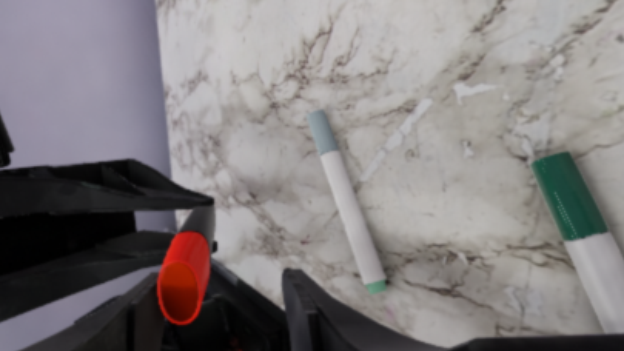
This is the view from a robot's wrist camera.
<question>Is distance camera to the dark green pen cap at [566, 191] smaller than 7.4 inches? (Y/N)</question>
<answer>Y</answer>
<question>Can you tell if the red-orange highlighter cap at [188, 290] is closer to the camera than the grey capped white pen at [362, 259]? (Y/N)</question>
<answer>Y</answer>
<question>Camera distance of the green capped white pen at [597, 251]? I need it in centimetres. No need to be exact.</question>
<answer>about 14 centimetres</answer>
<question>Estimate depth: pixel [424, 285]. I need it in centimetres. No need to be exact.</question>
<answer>about 20 centimetres</answer>
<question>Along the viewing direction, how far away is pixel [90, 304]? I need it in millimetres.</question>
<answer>about 537 millimetres</answer>
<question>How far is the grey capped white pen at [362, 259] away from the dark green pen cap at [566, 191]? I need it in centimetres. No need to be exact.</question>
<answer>about 11 centimetres</answer>
